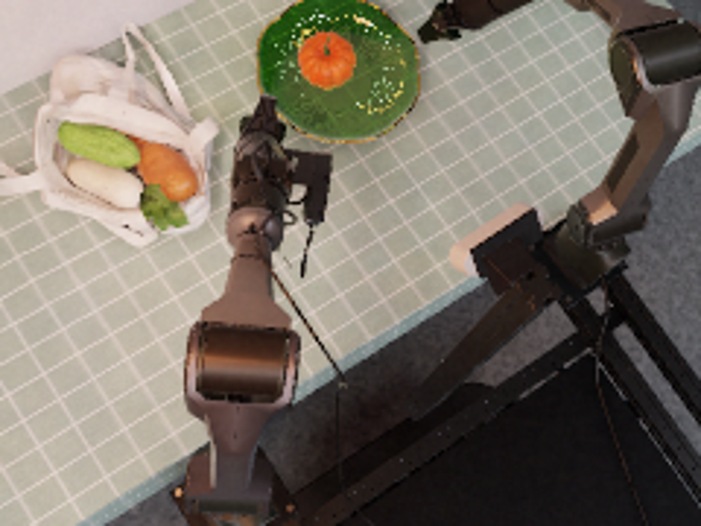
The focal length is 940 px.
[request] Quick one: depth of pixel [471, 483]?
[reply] Close to 1.28 m.
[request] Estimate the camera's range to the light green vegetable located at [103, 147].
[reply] The light green vegetable located at [103, 147] sits about 1.27 m away.
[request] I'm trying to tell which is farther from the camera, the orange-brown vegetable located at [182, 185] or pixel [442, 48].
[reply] That's pixel [442, 48].
